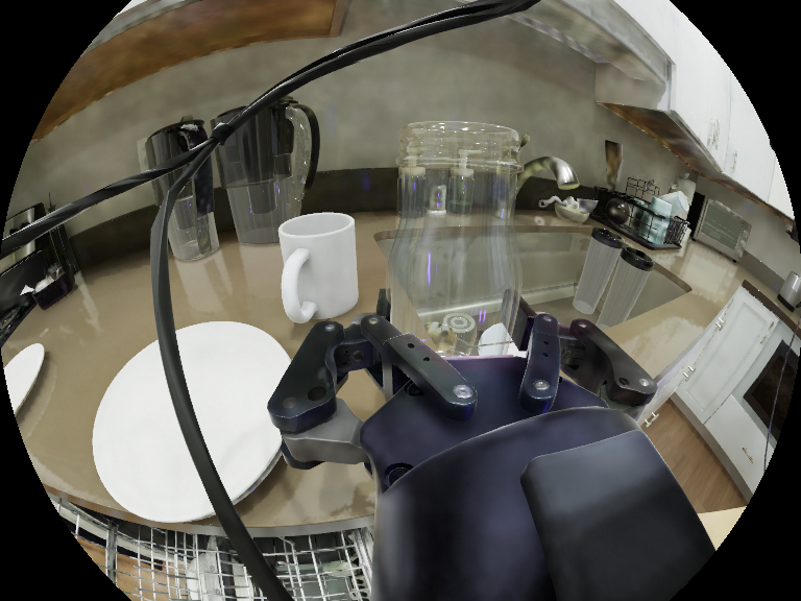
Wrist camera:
Looking at the image, is the white mug situated on the gripper's left or right?
A) left
B) right

A

Looking down the gripper's axis, how far ahead of the tips is the white mug?
A) 0.023 metres
B) 0.099 metres
C) 0.048 metres
D) 0.011 metres

B

